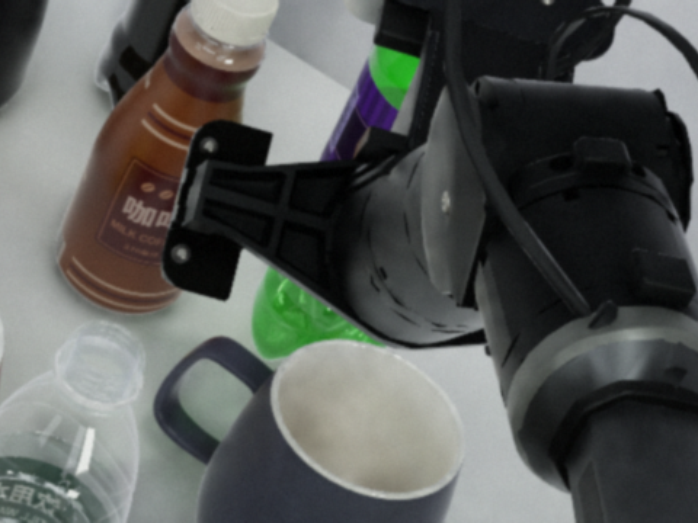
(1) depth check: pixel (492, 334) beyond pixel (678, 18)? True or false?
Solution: False.
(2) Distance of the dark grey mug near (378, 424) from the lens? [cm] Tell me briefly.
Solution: Estimated at 126.4cm.
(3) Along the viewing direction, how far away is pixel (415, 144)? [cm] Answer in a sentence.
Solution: It's 95.4cm away.
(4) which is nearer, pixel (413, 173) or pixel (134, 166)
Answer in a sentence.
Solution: I'd say pixel (413, 173).
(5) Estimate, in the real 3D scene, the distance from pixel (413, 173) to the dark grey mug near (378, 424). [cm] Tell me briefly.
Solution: Roughly 36.5cm.
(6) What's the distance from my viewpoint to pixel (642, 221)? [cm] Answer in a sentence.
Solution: I'd estimate 81.2cm.
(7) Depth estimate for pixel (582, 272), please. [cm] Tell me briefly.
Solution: 79.4cm or so.
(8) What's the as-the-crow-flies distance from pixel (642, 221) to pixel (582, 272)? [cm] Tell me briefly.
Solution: ~2.8cm
